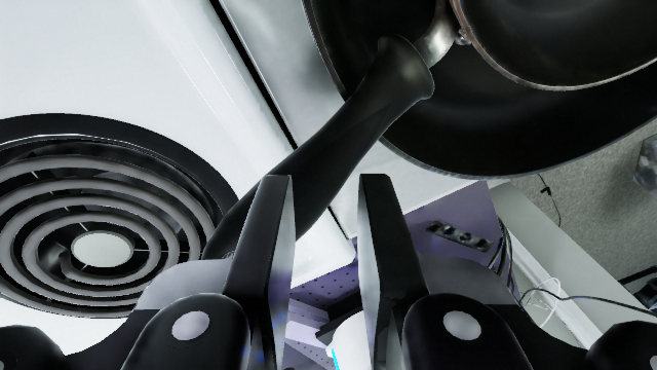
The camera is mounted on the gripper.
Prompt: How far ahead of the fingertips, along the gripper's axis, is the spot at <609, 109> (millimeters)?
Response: 146

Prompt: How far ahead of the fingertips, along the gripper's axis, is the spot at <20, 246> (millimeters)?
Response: 122

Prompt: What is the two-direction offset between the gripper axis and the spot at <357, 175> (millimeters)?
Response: 22 right and 64 down

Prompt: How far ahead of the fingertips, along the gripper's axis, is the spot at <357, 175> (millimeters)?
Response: 149

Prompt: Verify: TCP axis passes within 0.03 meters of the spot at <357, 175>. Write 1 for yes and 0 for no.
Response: 0

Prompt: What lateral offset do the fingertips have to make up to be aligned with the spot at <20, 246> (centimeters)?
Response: 22 left

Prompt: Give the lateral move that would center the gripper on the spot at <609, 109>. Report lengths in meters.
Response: 0.19 right

